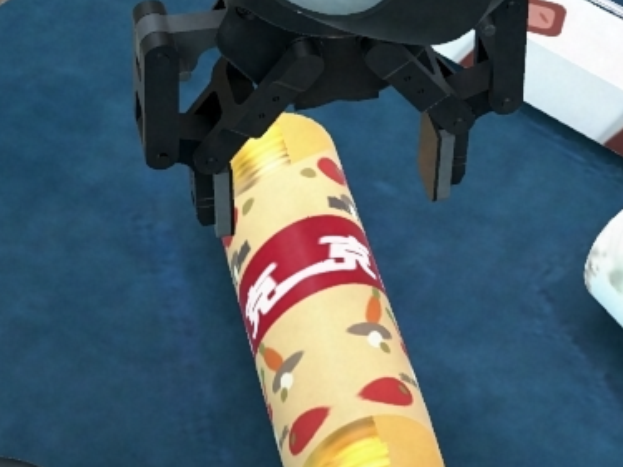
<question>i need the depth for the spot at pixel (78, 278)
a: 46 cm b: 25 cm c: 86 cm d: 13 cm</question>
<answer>c</answer>
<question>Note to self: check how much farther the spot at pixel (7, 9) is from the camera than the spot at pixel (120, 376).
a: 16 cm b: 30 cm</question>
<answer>a</answer>
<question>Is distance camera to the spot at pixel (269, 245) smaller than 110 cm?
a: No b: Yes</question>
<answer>b</answer>
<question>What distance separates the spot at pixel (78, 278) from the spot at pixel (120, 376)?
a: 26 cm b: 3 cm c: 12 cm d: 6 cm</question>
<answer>d</answer>
